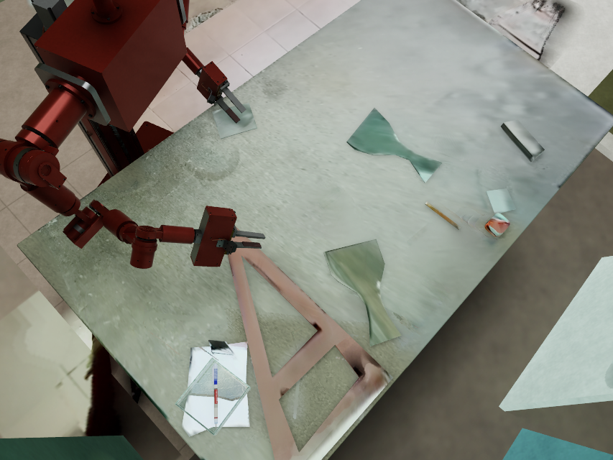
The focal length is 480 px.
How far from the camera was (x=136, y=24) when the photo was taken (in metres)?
1.118

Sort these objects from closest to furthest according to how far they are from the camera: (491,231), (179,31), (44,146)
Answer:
1. (44,146)
2. (179,31)
3. (491,231)

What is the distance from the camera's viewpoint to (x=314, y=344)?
1.420 m

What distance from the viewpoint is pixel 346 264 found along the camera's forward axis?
1527 millimetres

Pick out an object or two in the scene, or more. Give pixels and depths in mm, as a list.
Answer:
- small pale flat square (497, 204): 1652 mm
- small grey rectangular block (523, 141): 1730 mm
- thin grey rectangular plate (224, 122): 1700 mm

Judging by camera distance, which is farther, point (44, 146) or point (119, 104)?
point (119, 104)

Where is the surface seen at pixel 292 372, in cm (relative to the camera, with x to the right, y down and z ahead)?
(-4.1, 41.0, 138.5)

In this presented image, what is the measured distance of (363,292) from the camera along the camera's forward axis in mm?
1494

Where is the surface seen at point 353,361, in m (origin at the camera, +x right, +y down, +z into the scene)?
(0.140, 0.387, 1.408)

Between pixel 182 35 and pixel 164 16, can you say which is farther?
pixel 182 35

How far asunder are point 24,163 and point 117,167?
794mm

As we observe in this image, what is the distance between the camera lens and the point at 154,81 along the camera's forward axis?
4.189 ft

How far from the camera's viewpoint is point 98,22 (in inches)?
43.71

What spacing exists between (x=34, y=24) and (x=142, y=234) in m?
0.654

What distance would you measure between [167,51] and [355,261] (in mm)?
813

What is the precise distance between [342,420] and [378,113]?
1062mm

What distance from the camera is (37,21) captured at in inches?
51.16

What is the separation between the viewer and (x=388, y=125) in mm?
1744
